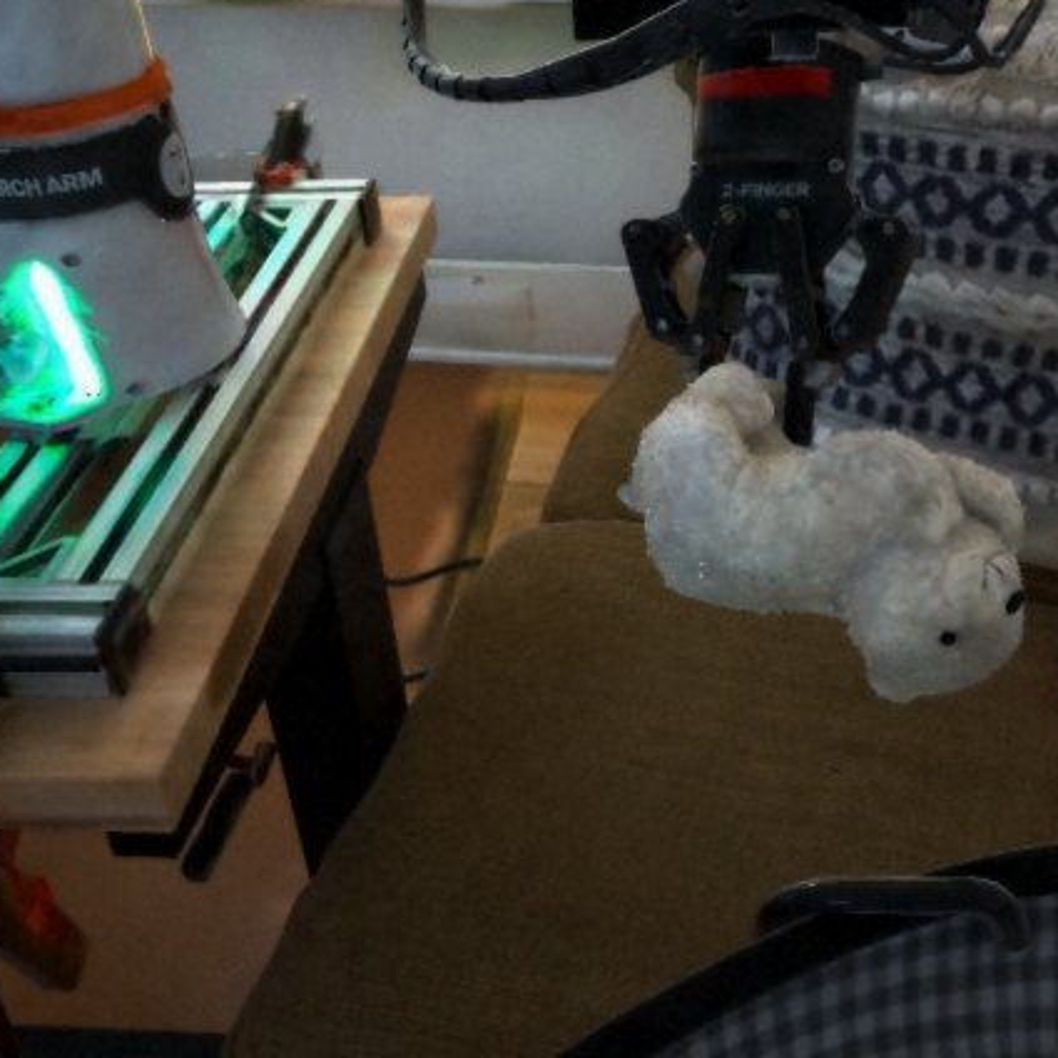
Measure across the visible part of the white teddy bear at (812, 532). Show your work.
Real size ≈ 16.7 cm
Edge pixels: (635, 459), (1023, 620)
Size in the image = √((1023 − 635)² + (620 − 459)²) = 420 px
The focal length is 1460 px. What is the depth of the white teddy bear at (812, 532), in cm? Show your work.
Depth = focal length × real size / size in the image = 1460 × 16.7 / 420 = 58.1 cm
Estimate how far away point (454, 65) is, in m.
2.12
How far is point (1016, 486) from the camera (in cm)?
106.2
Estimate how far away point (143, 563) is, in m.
0.68
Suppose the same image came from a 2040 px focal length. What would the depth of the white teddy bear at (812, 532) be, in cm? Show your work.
Depth = focal length × real size / size in the image = 2040 × 16.7 / 420 = 81.1 cm
